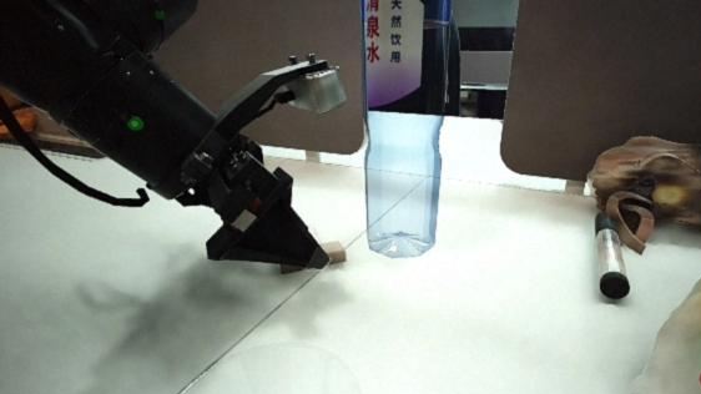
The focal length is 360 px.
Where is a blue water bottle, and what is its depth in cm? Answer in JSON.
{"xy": [399, 95], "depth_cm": 24.2}
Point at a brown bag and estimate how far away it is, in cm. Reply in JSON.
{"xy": [639, 195], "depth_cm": 34.4}
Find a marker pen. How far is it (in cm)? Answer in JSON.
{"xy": [603, 223], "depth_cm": 33.2}
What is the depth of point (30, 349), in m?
0.20
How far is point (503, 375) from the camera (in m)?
0.19
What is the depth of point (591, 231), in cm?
35.9
